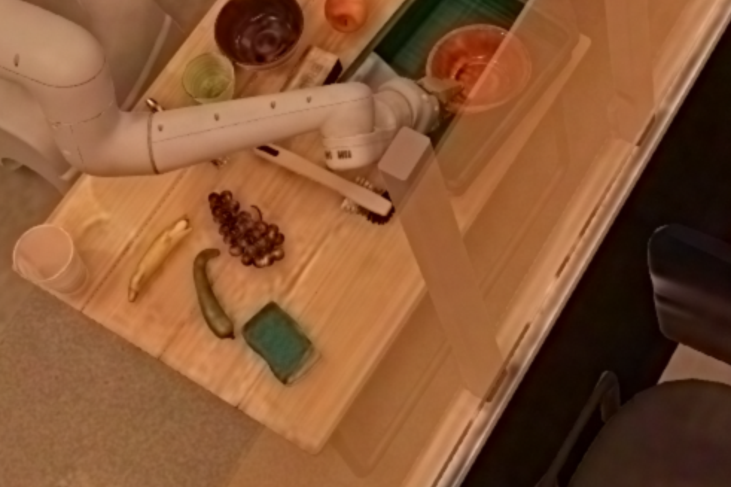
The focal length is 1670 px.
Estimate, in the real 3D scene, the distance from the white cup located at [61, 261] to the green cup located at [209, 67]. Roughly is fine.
0.4 m.
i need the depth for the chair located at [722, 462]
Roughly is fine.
2.3 m.
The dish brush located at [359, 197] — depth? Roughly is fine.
2.6 m.
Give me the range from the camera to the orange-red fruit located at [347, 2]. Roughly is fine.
2.7 m.
